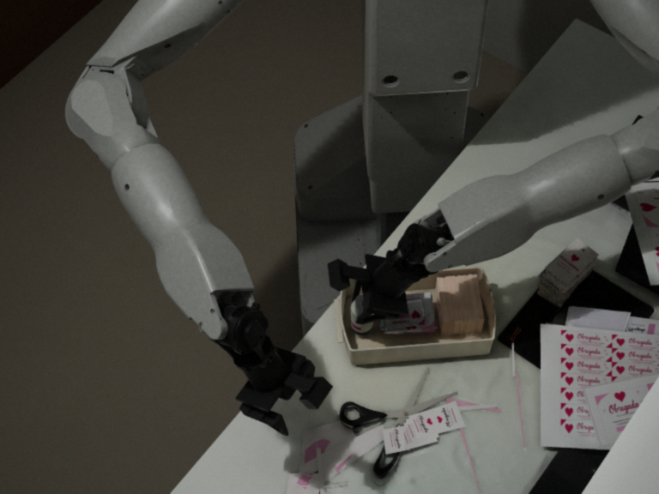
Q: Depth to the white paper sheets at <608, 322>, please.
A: 6 feet
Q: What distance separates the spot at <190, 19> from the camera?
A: 6 feet
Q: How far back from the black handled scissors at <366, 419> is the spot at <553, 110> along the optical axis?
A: 1 foot
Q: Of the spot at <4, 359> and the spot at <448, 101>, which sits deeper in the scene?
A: the spot at <4, 359>
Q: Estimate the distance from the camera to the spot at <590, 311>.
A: 6 feet
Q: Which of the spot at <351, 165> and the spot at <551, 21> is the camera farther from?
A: the spot at <551, 21>
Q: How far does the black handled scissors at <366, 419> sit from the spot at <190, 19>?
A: 2 feet
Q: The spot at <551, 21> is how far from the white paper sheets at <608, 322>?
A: 4 feet
